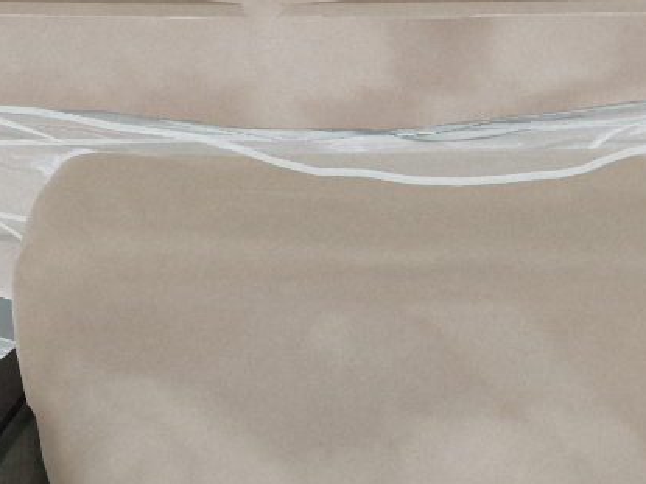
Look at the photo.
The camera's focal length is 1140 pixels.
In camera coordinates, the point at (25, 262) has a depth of 3.0 inches.
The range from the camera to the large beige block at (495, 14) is 4.5 inches.
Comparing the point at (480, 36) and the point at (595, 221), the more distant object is the point at (480, 36).
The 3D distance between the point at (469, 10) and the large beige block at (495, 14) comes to 0.1 inches.
